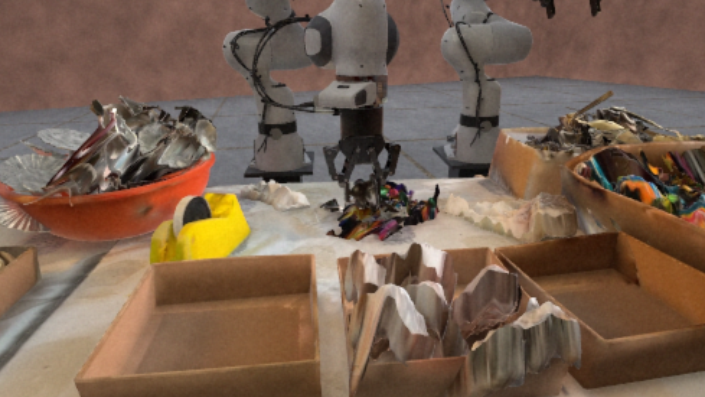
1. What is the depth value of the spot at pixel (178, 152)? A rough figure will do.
approx. 0.89 m
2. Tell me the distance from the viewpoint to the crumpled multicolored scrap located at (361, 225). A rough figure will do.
approx. 0.83 m
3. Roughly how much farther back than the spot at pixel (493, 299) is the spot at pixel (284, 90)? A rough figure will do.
approx. 0.69 m
